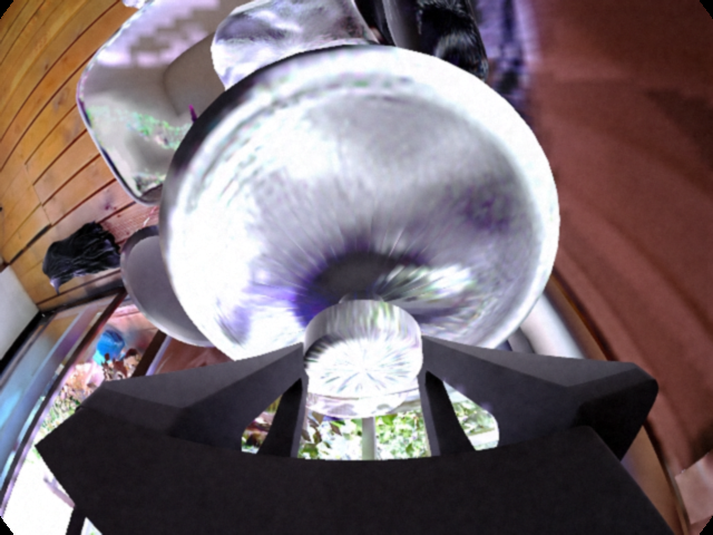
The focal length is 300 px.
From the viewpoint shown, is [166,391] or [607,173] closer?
[166,391]

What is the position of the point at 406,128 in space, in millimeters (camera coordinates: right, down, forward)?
(15, -43, 85)

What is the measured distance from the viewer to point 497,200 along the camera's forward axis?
98 mm

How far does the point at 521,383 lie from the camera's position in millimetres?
37

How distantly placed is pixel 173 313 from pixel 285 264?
368 mm

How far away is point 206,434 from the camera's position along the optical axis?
0.033 meters

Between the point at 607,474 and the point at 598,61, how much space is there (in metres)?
0.244

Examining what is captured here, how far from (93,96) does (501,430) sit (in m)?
0.428

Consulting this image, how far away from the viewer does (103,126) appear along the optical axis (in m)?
0.229

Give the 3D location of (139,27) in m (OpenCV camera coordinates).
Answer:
(-0.222, -0.246, 0.177)

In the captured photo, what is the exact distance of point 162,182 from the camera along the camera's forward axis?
30.8cm

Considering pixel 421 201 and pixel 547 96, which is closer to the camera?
pixel 421 201

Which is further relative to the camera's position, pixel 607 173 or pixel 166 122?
pixel 166 122

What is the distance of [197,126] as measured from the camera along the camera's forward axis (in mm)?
86

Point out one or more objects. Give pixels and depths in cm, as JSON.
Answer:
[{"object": "sliding glass door", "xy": [60, 334], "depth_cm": 77.2}, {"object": "black cloth", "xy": [93, 255], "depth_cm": 81.2}, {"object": "round lid", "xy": [272, 243], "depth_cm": 10.1}]

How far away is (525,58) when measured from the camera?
0.216m

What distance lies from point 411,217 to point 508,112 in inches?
2.03

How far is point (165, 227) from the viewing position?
0.108 m
